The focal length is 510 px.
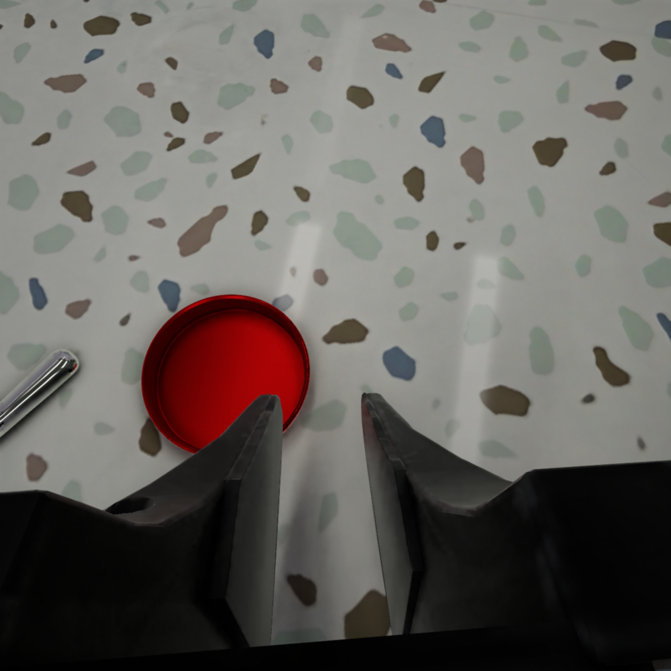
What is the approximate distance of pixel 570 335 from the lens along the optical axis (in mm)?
217

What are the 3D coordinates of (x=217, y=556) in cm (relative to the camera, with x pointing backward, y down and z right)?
(-7.7, 3.4, -1.8)

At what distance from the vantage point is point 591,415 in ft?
0.676

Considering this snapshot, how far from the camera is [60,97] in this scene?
257 mm

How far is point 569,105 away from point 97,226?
0.782 ft

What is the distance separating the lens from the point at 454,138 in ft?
0.819

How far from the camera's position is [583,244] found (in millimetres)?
231

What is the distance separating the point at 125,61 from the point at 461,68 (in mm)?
175

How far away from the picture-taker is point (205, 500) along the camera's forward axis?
7.5 cm

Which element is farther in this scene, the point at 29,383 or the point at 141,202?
the point at 141,202

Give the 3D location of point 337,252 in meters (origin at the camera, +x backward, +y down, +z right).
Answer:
(-0.229, -0.037, 0.001)

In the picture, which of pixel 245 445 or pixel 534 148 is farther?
pixel 534 148

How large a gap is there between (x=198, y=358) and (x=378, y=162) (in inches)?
4.96

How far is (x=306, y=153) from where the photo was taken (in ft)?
0.809

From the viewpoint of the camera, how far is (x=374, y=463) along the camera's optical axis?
12.5 cm

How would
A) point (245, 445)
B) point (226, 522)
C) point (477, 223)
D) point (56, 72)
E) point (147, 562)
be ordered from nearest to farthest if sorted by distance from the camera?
1. point (147, 562)
2. point (226, 522)
3. point (245, 445)
4. point (477, 223)
5. point (56, 72)

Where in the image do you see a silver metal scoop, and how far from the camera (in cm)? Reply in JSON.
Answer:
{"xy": [36, 387], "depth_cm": 20.1}

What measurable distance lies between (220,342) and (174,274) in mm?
39
